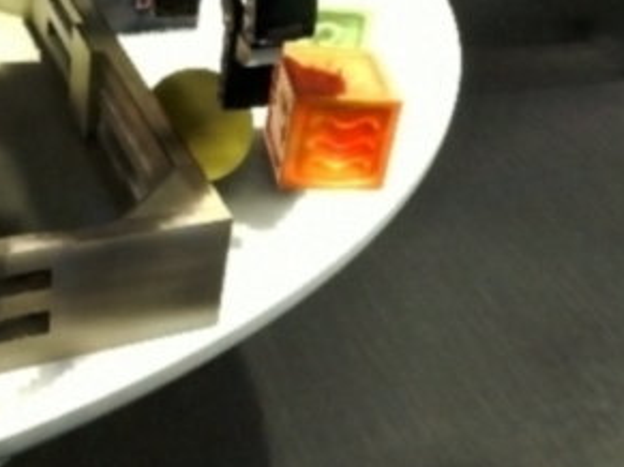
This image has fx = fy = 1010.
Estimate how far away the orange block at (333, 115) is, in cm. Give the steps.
Actual span ≈ 7.3 cm
Opposite edges: (331, 188), (335, 47)
Span in pixels = √((335 - 331)² + (188 - 47)²) = 141 px
Distance from the camera = focal length × actual span / span in pixels = 1010 × 7.3 / 141 = 52.3 cm
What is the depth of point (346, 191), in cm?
50.7
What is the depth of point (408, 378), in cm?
145.4
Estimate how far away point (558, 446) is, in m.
1.398
